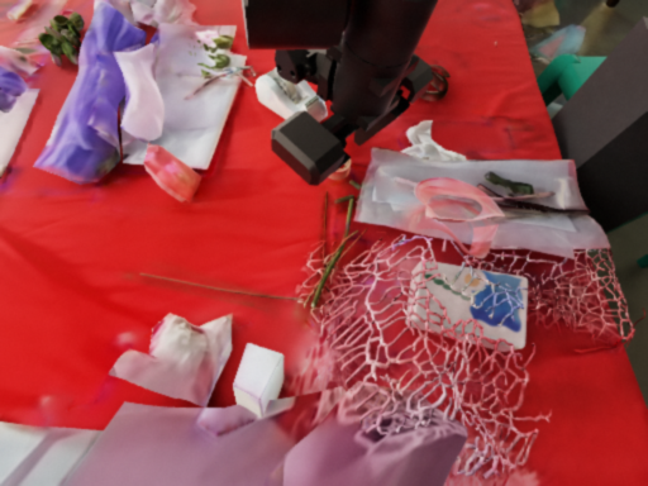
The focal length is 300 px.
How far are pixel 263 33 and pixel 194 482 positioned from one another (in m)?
0.334

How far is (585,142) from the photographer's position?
0.410m

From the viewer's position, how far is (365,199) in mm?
374

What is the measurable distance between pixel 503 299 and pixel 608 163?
0.283m

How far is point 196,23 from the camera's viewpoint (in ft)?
1.735

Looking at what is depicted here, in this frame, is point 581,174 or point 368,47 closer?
point 368,47

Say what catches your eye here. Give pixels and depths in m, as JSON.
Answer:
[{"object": "purple paper", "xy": [72, 139], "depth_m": 0.364}, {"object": "pink branching mesh", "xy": [441, 400], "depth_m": 0.225}, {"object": "crumpled wrapper", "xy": [182, 368], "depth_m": 0.257}]

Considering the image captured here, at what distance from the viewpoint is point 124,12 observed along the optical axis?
50.3 centimetres

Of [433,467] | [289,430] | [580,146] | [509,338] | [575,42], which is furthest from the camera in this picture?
[575,42]

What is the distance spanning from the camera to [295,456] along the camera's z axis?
235mm

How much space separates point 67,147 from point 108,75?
126mm

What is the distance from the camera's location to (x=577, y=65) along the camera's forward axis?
0.643m

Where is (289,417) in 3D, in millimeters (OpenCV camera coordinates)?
(-30, 149, 255)

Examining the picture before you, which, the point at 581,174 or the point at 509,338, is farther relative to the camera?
the point at 581,174

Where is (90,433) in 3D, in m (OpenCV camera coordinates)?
(-0.209, 0.171, 0.268)

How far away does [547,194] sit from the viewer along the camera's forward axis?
1.199 ft

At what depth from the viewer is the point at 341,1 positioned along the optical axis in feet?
0.580

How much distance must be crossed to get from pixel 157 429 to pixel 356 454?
0.170 m
